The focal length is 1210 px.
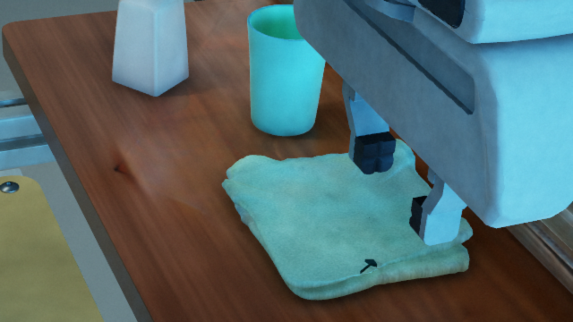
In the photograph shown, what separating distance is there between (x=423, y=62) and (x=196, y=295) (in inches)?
6.47

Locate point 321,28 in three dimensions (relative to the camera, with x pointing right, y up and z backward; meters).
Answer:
(0.017, 0.064, -0.585)

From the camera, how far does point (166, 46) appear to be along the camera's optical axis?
2.430ft

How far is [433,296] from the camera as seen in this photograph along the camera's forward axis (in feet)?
1.944

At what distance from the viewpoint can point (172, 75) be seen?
2.476 feet

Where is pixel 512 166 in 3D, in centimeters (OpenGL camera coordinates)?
(8.5, -0.2, -45.4)

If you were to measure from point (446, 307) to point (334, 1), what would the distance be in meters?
0.157

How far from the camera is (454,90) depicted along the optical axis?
48.5 centimetres

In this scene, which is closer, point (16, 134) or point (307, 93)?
point (307, 93)

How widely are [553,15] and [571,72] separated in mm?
26

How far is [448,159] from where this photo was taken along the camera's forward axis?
49.1cm

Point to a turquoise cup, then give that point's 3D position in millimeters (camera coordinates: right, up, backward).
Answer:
(293, 65), at (4, 54, -687)

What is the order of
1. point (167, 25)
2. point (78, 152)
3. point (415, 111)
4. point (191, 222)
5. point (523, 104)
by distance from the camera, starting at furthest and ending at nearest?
1. point (167, 25)
2. point (78, 152)
3. point (191, 222)
4. point (415, 111)
5. point (523, 104)

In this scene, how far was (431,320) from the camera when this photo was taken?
1.891ft

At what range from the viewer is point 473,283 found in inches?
23.79

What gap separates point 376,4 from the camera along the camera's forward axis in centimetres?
50.3

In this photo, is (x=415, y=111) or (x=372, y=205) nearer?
(x=415, y=111)

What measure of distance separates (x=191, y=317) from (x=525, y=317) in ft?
0.527
